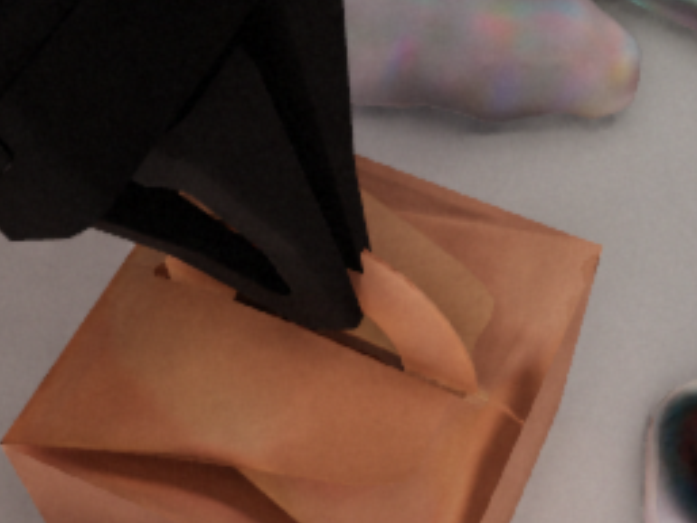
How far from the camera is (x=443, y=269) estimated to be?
0.286 meters

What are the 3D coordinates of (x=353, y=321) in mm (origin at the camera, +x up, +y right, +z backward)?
(-12, 1, -257)

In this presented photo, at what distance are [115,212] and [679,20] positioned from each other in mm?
252

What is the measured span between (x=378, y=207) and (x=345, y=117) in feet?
0.206

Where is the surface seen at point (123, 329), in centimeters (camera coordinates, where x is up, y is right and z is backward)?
(-1.4, -4.7, -28.1)

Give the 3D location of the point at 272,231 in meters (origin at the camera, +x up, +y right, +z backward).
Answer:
(0.005, -0.013, -0.223)

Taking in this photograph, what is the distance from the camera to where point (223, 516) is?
0.262m

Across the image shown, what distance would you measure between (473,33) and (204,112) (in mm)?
208

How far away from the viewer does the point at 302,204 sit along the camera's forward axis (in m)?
0.227

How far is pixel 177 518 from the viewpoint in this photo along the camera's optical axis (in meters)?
0.262

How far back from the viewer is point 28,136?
17.4 cm

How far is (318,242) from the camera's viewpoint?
235 mm

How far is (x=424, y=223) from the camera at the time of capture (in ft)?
0.964

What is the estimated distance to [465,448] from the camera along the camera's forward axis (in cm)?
26.5

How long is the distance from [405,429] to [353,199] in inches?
2.05

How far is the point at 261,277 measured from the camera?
25.5 cm

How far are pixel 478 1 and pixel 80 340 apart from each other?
0.176 meters
